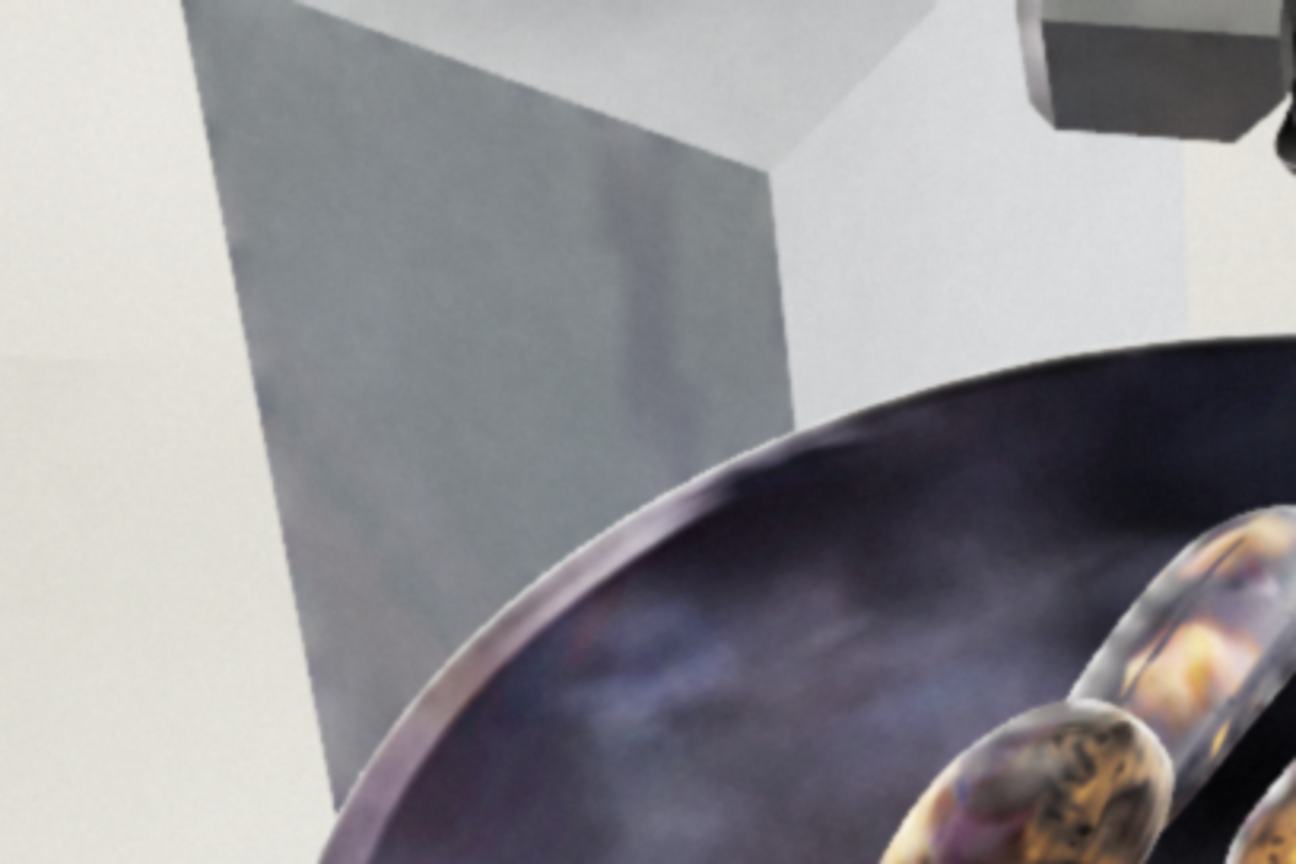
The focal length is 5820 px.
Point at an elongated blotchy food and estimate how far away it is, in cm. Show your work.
Position in the image: (1281, 557)
Opposite edges: (1144, 593), (1272, 698)
Apparent size = sqrt((1272 - 1144)^2 + (698 - 593)^2) = 166 px
True size: about 2.7 cm
Distance from the camera = focal length * true size / apparent size = 5820 * 2.7 / 166 = 94.7 cm
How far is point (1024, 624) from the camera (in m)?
0.976
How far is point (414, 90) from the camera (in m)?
1.109
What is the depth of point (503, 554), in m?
1.191
